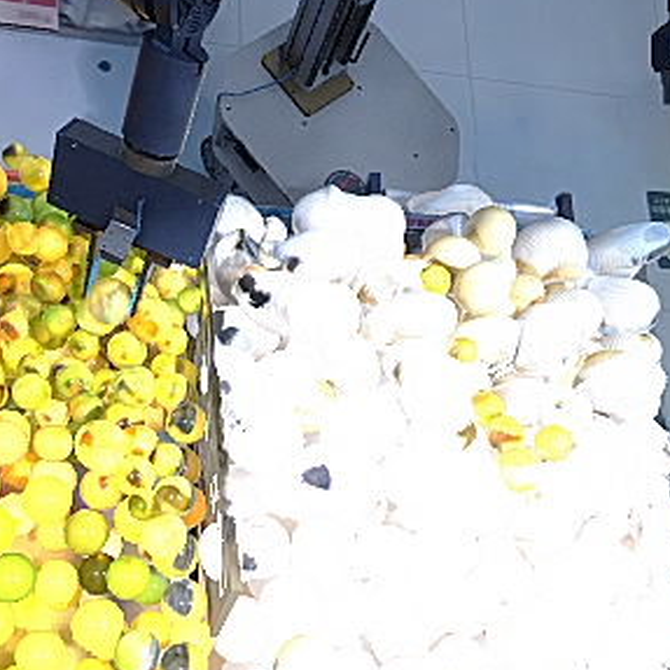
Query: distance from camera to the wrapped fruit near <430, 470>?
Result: About 82.6 cm.
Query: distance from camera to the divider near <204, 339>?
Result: About 92.7 cm.
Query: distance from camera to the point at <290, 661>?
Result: About 73.7 cm.
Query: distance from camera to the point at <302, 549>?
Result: About 82.7 cm.
